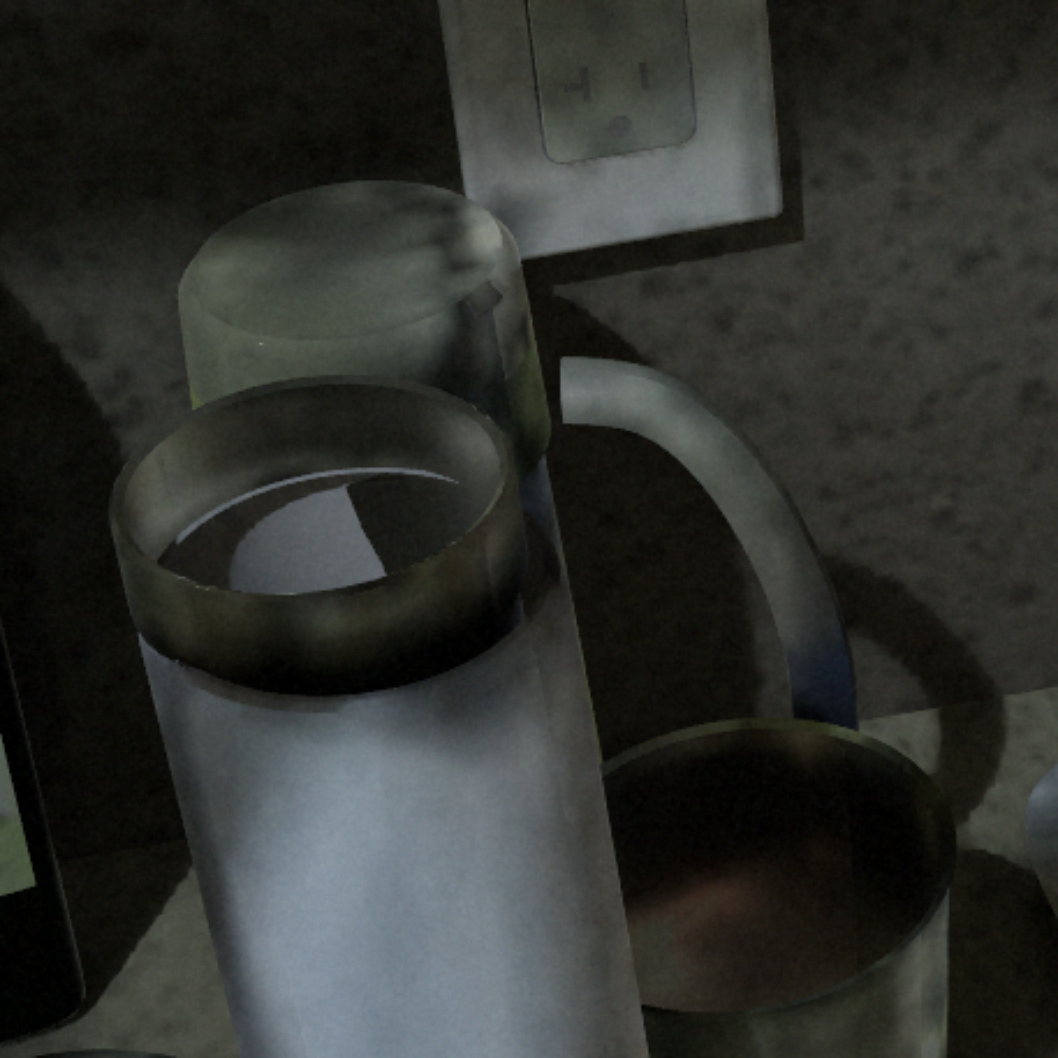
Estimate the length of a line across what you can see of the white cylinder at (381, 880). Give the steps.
Actual size ≈ 7.3 cm
Opposite edges: (206, 920), (610, 828)
Apparent size = √((610 − 206)² + (920 − 828)²) = 414 px
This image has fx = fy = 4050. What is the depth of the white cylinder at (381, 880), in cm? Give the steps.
Depth = focal length × actual size / apparent size = 4050 × 7.3 / 414 = 71.4 cm
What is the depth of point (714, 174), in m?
0.89
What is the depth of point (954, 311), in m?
0.93
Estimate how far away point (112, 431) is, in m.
0.91
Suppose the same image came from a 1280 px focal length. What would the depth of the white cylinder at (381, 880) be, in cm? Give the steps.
Depth = focal length × actual size / apparent size = 1280 × 7.3 / 414 = 22.6 cm
